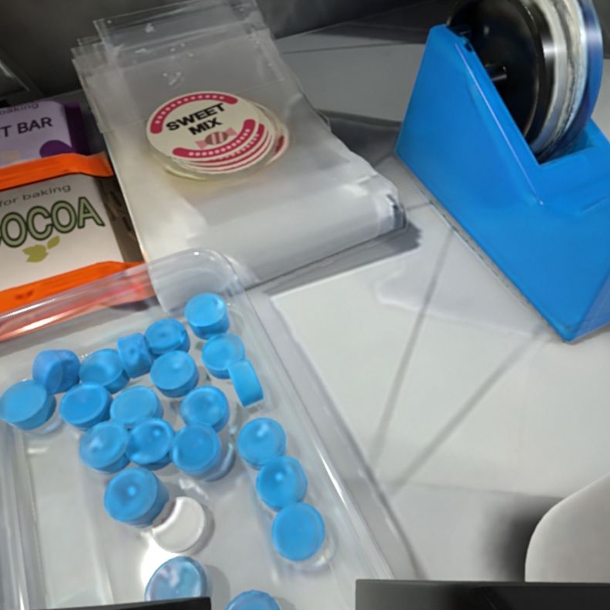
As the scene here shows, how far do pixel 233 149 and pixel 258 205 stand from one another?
0.032 metres

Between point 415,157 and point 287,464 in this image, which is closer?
point 287,464

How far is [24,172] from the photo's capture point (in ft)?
0.889

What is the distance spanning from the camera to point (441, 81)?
23.5cm

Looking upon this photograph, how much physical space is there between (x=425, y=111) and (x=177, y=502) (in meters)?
0.229

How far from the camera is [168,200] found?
246mm

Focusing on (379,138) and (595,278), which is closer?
(595,278)

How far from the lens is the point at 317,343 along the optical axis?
214 mm

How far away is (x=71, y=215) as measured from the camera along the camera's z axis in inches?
9.87

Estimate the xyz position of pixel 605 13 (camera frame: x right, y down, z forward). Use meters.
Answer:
(0.231, -0.223, 0.346)

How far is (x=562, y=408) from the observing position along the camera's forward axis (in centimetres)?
18.7

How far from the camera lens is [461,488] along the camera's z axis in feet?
0.561

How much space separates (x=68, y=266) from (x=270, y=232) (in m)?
0.098

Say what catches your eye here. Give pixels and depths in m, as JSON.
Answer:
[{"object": "blue tape dispenser", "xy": [457, 138], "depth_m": 0.235}, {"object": "blue cylinder", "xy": [305, 541], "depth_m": 0.153}]

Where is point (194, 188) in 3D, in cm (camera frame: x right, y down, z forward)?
(-5.9, -6.2, 25.1)

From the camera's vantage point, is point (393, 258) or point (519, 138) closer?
point (519, 138)

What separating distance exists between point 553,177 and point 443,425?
0.123 m

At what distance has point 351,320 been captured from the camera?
220 millimetres
